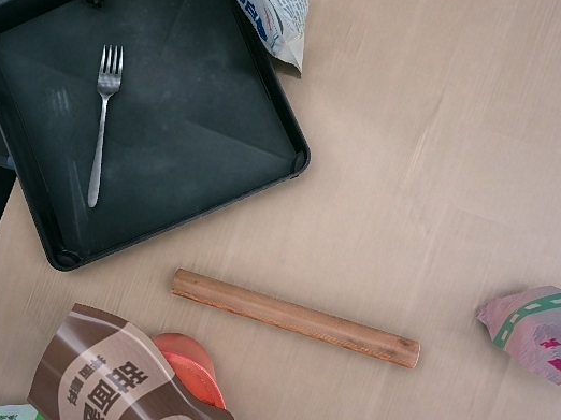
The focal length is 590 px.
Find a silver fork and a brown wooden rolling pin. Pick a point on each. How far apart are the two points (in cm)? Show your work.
Silver fork: at (104, 84), depth ≈ 61.8 cm
Brown wooden rolling pin: at (385, 342), depth ≈ 54.9 cm
Difference across the image ≈ 37.6 cm
Depth difference = 61.8 − 54.9 = 6.9 cm
Total distance = √(difference across the image² + depth difference²) = √(37.6² + 6.9²) = 38.2 cm
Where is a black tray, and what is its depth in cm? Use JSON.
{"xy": [226, 125], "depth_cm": 60.4}
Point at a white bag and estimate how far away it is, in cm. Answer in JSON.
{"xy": [272, 28], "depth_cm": 48.0}
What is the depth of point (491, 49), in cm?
58.3
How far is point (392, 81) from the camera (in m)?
0.592
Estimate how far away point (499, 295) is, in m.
0.565
